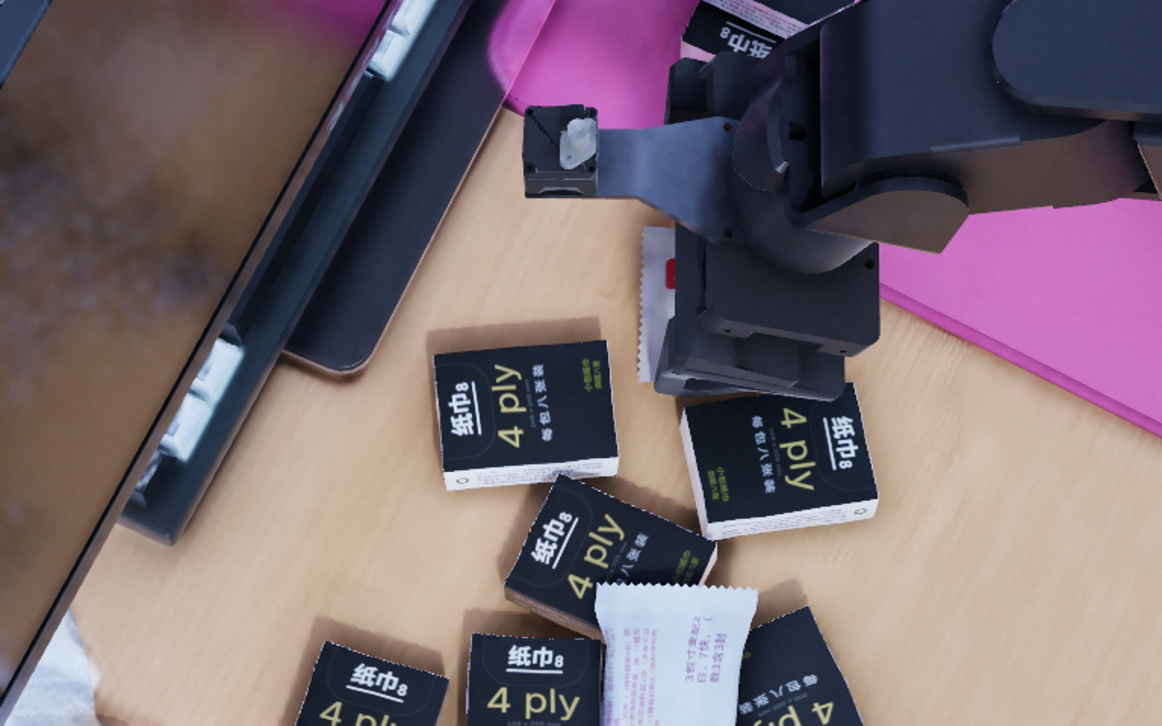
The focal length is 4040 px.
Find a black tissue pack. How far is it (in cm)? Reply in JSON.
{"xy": [761, 480], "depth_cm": 145.4}
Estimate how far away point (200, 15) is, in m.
1.208
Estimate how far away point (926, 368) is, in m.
1.495
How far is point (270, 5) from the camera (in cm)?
127.6
